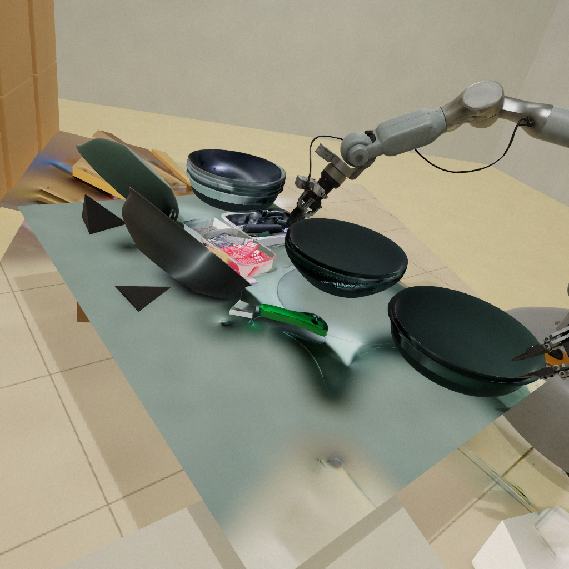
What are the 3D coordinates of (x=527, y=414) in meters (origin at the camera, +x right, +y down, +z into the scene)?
(0.623, 0.333, 1.166)

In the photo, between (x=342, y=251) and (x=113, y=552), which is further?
(x=342, y=251)

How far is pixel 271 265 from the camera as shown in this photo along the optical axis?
1.20 metres

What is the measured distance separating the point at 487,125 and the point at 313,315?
0.76 m

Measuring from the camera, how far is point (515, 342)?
3.334 feet

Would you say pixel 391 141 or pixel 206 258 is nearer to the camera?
pixel 206 258

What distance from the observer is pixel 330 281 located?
1069 millimetres

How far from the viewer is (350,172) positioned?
1324mm

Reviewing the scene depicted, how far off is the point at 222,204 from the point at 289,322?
58.4 centimetres

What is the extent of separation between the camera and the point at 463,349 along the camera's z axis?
1.04 m

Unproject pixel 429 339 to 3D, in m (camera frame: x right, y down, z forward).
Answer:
(0.334, 0.127, 1.047)

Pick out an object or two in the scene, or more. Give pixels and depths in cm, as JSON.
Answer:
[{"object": "clear box", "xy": [243, 271], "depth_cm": 113.4}, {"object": "black wok", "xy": [189, 260], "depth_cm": 87.2}]

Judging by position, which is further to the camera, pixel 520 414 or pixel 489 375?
pixel 520 414

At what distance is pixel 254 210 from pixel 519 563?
110.4cm

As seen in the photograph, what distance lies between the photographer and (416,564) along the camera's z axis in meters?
0.66

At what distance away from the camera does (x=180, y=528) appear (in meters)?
0.64

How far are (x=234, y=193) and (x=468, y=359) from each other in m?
0.81

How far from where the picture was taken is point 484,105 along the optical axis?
3.898 feet
